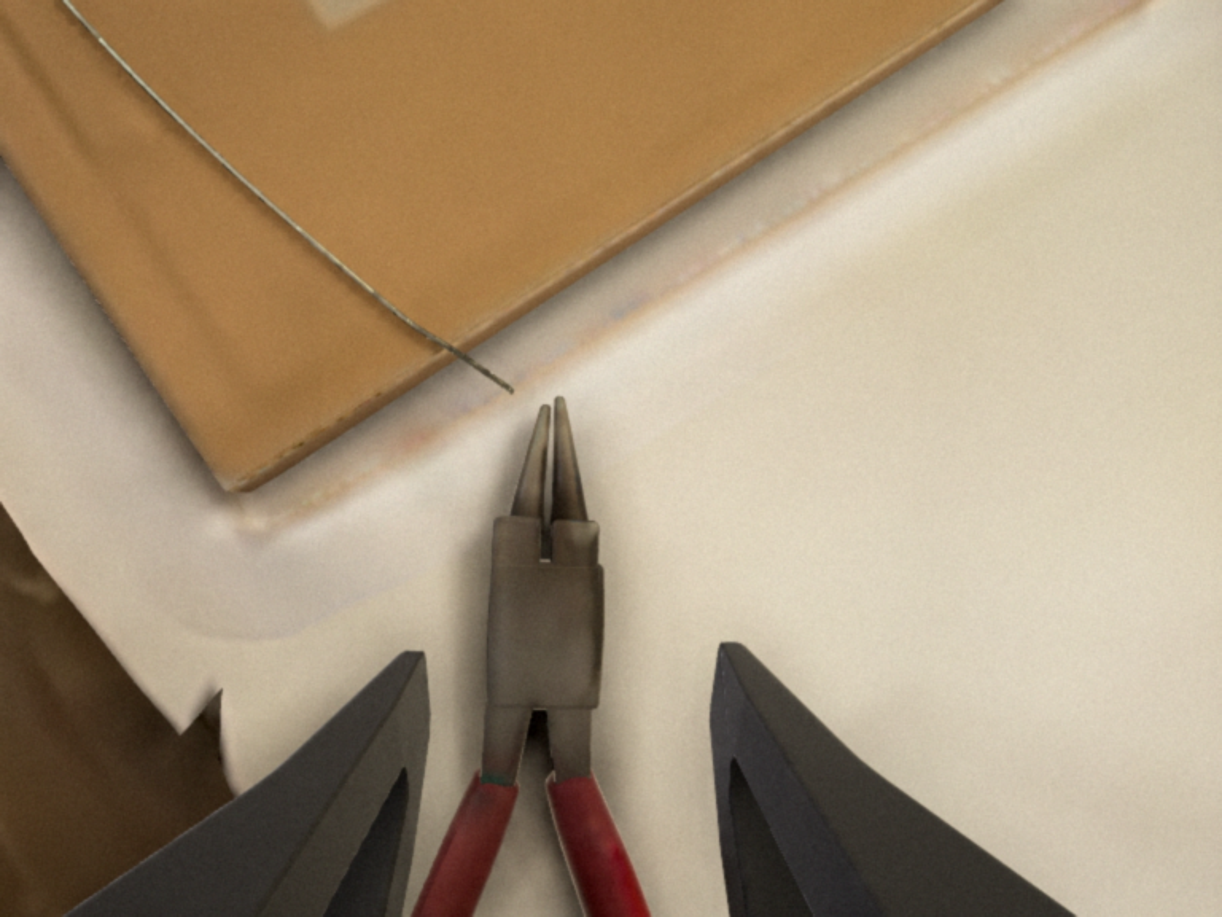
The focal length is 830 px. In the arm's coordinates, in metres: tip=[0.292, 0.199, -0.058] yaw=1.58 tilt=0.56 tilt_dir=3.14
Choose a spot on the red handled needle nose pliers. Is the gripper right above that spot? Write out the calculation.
Red handled needle nose pliers: at (565, 647)
Spot straight below the gripper: (571, 673)
Offset right in the image ≈ -0.001 m
Offset up in the image ≈ 0.003 m
Image right, in the arm's axes = (cos(yaw), sin(yaw)) = (cos(1.58), sin(1.58)) = (-0.009, 1.000)
Image up, in the arm's axes = (-sin(yaw), cos(yaw)) = (-1.000, -0.009)
Move = offset right * image right + offset up * image up = -0.001 * (-0.009, 1.000) + 0.003 * (-1.000, -0.009) = (-0.003, -0.001) m
Target = tip + move = (0.292, 0.199) + (-0.003, -0.001) = (0.289, 0.198) m
Length of the move = sqrt((-0.003)^2 + (-0.001)^2) = 0.003 m
Lined up (within 0.02 m)? 0.003 < 0.02, so yes
